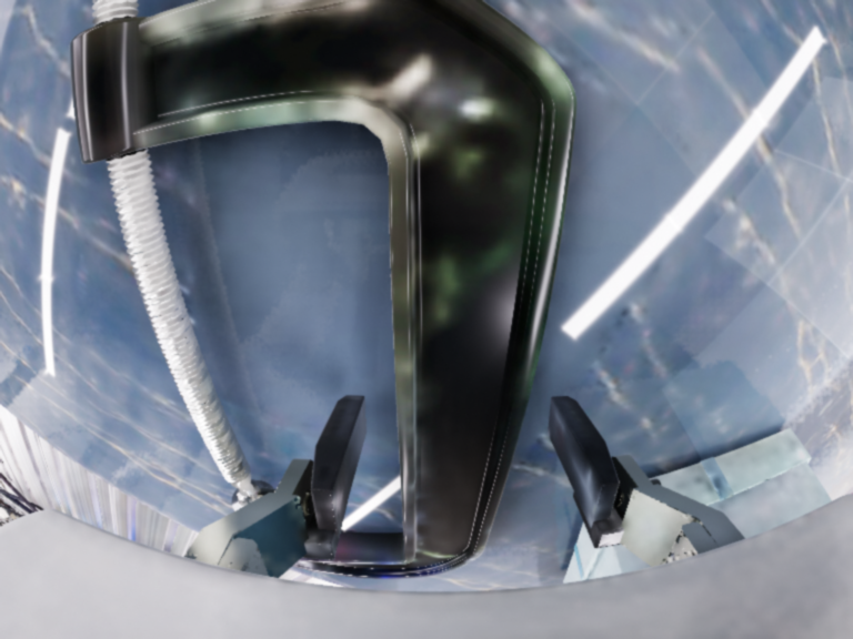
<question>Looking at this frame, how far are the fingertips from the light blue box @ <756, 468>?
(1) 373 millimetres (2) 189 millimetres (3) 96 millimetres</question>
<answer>(2)</answer>
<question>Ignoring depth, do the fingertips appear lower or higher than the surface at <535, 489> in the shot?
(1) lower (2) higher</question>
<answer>(2)</answer>
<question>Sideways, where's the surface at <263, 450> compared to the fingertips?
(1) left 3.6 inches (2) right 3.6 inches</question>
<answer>(1)</answer>
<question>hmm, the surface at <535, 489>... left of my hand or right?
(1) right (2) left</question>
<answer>(1)</answer>
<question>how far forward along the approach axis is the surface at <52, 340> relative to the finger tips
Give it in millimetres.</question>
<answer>9 millimetres</answer>
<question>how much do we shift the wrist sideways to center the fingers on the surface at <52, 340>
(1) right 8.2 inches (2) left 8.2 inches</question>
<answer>(2)</answer>
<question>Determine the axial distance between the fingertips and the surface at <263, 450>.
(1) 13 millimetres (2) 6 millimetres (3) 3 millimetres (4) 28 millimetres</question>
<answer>(4)</answer>
